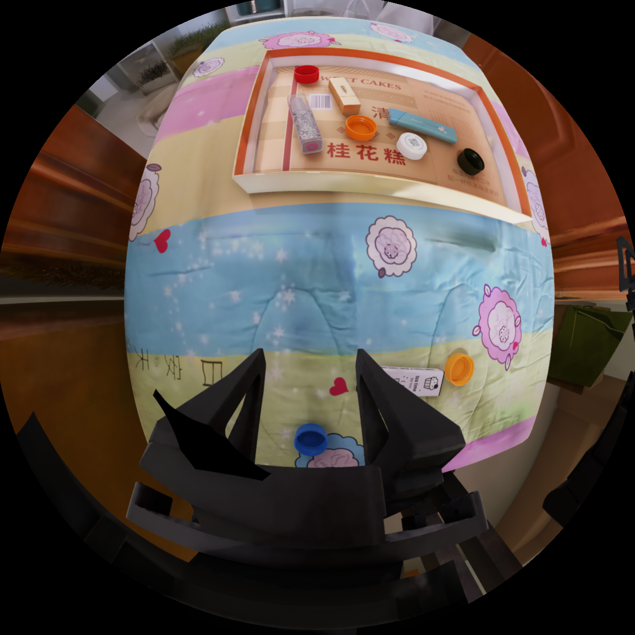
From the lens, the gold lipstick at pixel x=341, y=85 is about 15cm away.
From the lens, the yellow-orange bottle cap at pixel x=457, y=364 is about 19cm away.
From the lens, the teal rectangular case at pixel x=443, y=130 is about 16cm away.
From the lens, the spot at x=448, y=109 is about 16cm away.
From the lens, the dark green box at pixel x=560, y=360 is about 32cm away.
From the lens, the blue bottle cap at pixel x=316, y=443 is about 19cm away.
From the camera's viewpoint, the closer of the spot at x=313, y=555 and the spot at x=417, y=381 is the spot at x=313, y=555.
